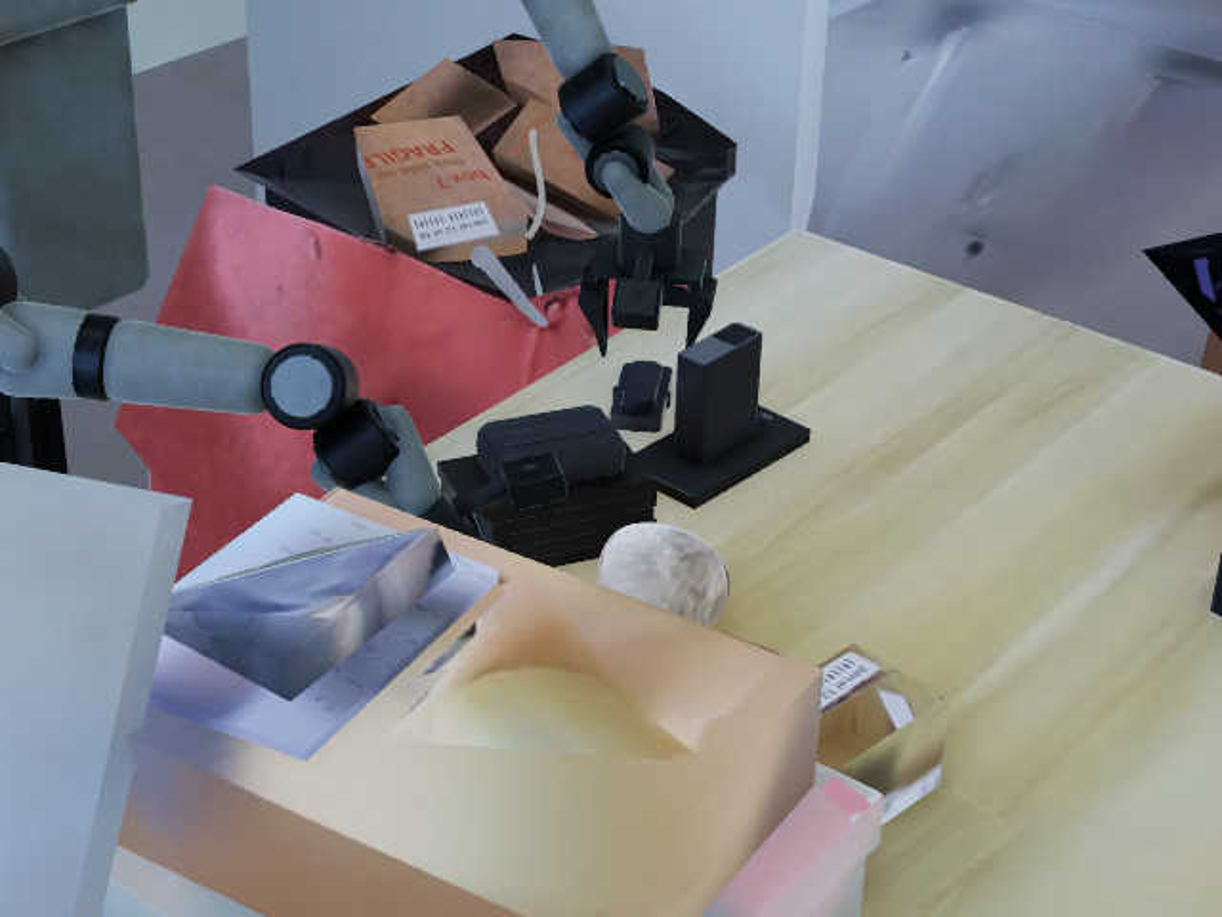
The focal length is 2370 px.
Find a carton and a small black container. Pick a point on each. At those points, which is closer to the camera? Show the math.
Carton: pixel (417, 184), depth: about 280.2 cm
Small black container: pixel (642, 396), depth: about 220.1 cm
Depths: 220.1 < 280.2
Closer to the camera: small black container
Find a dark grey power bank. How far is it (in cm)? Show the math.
Pixel: (718, 379)
Opposite edges: (714, 456), (720, 328)
Size in pixels = sqrt((720 - 714)^2 + (456 - 328)^2) = 128 px
Real size: about 11.4 cm
Depth = focal length * real size / size in pixels = 2370 * 11.4 / 128 = 211.1 cm
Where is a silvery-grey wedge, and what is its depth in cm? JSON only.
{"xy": [237, 635], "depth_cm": 129.2}
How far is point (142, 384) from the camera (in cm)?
173.9
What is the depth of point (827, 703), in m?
1.717
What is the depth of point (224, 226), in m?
2.854
